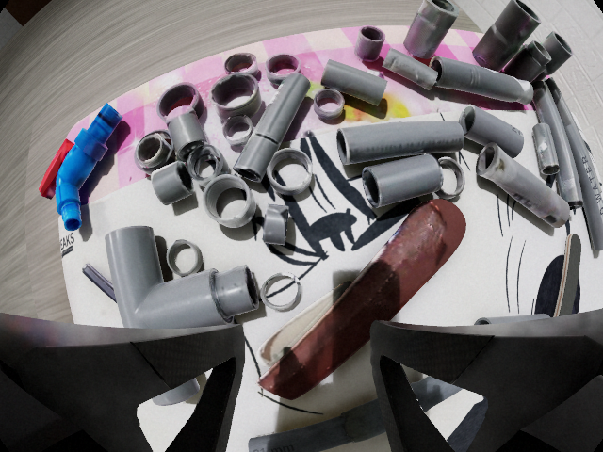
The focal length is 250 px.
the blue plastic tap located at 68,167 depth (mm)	137
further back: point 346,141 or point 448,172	point 448,172
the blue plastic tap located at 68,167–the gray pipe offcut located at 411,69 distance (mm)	284
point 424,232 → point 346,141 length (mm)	73
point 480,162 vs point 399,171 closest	point 399,171
